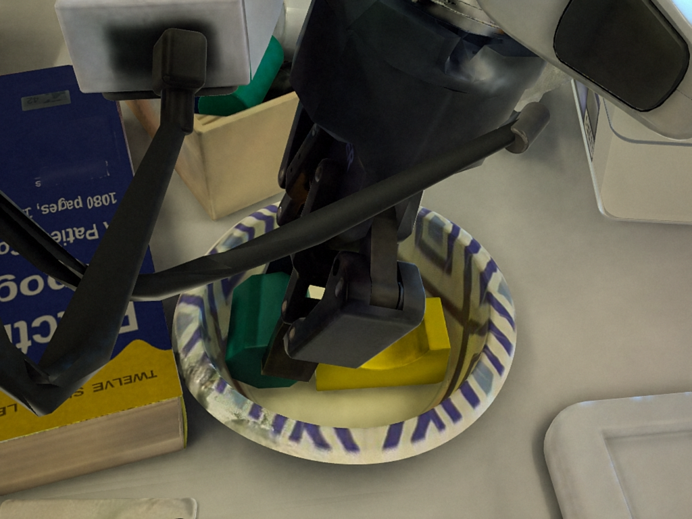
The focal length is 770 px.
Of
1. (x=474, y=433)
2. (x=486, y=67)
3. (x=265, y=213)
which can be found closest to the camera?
(x=486, y=67)

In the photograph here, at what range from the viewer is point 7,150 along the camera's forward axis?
0.402 meters

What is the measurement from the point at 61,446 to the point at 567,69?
24.0 centimetres

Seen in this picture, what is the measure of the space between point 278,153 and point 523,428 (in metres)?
0.194

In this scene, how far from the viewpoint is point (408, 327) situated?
0.242 m

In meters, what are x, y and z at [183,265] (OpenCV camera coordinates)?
(-0.029, 0.001, 0.136)

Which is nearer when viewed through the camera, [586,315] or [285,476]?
[285,476]

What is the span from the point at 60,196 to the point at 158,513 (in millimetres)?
162

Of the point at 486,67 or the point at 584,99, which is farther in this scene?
the point at 584,99

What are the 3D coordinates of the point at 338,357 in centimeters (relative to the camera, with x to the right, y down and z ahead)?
(-0.3, 3.5, 27.2)

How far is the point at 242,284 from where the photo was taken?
35.0 cm

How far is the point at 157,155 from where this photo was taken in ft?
0.462

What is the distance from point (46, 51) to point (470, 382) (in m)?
0.393

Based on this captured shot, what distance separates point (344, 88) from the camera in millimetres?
226

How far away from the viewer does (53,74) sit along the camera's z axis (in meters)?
0.446

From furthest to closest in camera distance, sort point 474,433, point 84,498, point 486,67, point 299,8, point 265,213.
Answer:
1. point 299,8
2. point 265,213
3. point 474,433
4. point 84,498
5. point 486,67

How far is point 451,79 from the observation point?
21.4cm

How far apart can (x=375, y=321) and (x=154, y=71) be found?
0.112m

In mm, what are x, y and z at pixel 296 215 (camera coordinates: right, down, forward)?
(-21, -19, 327)

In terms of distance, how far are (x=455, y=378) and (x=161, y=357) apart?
131mm

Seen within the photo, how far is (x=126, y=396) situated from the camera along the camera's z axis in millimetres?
308

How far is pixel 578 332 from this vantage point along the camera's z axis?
0.386 metres

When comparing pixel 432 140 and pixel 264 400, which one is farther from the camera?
pixel 264 400
